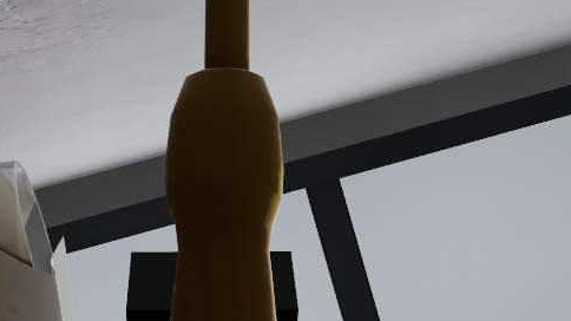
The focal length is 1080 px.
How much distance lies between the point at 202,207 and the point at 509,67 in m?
1.82

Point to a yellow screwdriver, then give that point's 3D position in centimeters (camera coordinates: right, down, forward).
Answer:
[222,115], at (-0.9, -0.6, 15.0)

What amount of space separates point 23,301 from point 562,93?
143.5 cm

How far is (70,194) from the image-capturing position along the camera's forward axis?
1825 millimetres

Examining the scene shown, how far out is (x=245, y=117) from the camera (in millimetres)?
150

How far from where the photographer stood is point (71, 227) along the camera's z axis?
180.1 cm

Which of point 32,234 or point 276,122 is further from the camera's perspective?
point 32,234

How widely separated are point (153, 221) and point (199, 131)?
1.68m

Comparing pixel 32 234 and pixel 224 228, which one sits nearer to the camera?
pixel 224 228

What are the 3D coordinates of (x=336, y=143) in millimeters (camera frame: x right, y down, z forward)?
(88, -30, 1874)

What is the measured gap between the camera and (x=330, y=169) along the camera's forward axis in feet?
6.07

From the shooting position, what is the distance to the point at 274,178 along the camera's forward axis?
15.2 cm

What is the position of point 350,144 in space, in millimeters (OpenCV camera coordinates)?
(113, -28, 1876)

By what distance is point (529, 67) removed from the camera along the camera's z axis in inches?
75.44

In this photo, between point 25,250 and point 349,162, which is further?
point 349,162

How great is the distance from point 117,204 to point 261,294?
1705mm

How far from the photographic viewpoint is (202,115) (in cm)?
15.0

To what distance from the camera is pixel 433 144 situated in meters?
1.87
